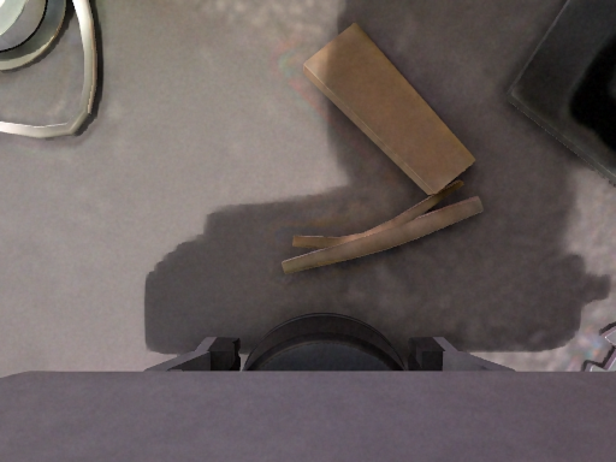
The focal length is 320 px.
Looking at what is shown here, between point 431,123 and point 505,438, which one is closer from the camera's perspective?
point 505,438

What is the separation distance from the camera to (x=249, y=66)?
14.9 cm

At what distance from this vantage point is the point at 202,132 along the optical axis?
0.496 feet

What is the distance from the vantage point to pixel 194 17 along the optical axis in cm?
14.8

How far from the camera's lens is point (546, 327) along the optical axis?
15.7 centimetres

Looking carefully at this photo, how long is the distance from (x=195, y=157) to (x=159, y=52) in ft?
0.167

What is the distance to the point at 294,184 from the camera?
0.501 ft

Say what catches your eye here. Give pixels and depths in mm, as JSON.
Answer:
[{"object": "small wooden block", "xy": [360, 81], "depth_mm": 139}, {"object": "thin curved band", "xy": [90, 75], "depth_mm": 144}, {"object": "wooden splinter", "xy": [335, 252], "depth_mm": 147}]

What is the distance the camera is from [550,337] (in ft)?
0.518

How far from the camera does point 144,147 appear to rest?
0.496 ft

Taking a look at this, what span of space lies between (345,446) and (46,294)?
0.164m

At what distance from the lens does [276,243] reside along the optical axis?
0.154 meters

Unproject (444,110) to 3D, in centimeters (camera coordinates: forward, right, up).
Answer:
(15.1, 6.5, 5.7)

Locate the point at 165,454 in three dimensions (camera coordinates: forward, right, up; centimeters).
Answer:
(6.2, -2.8, -4.3)

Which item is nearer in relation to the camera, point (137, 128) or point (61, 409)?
point (61, 409)

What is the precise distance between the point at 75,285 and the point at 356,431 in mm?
152
